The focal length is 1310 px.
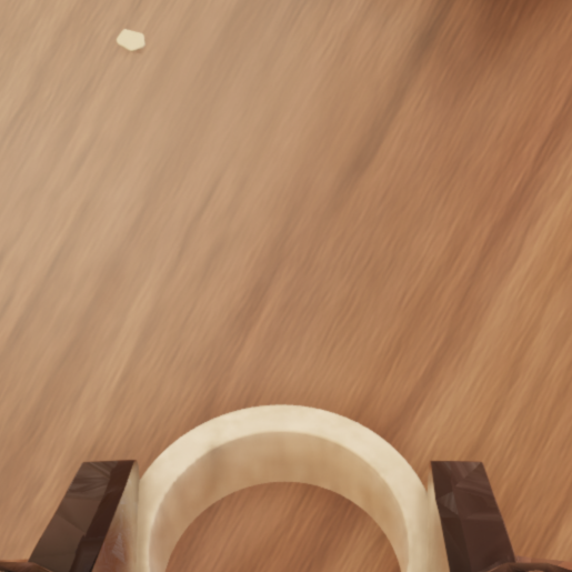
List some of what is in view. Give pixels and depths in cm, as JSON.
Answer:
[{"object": "pale wood ring", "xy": [251, 444], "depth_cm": 17.3}]

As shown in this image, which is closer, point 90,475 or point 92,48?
point 90,475

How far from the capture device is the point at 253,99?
0.715 ft

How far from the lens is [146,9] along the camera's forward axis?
22.0 cm

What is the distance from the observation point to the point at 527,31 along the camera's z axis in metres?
0.219

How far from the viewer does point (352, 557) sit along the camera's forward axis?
20.9cm

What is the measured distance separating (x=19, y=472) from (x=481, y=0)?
10.8 centimetres

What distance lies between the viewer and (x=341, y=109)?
0.217 metres

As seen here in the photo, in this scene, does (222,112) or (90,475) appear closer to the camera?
(90,475)

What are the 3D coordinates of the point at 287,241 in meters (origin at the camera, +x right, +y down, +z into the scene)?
(0.000, -0.007, 0.215)

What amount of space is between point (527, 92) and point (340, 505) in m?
0.074

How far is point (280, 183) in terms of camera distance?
0.216 metres

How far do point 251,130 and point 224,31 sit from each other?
0.017 metres

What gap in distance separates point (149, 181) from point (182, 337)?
0.026 m

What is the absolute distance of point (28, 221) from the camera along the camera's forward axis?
0.216m

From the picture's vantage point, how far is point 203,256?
0.705 feet

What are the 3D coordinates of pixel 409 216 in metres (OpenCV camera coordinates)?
(0.020, -0.011, 0.215)
